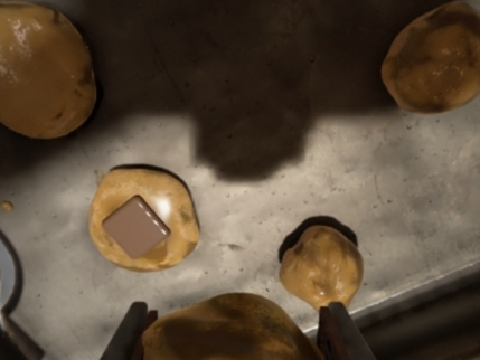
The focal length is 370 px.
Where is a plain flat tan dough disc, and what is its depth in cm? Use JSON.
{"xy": [53, 79], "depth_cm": 17.8}
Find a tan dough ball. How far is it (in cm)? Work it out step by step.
Location: (317, 270)
Opposite edges: (293, 248), (357, 291)
Size in the image = √((357 - 293)² + (291 - 248)²) = 77 px
True size ≈ 3.8 cm
Depth = focal length · true size / size in the image = 370 · 3.8 / 77 = 18.3 cm
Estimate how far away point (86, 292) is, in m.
0.224
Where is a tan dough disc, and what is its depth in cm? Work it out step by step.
Location: (157, 202)
Opposite edges: (88, 220), (196, 220)
Size in the image = 196 - 88 = 108 px
True size ≈ 5.8 cm
Depth = focal length · true size / size in the image = 370 · 5.8 / 108 = 19.9 cm
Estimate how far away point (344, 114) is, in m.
0.191
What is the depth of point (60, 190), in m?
0.204
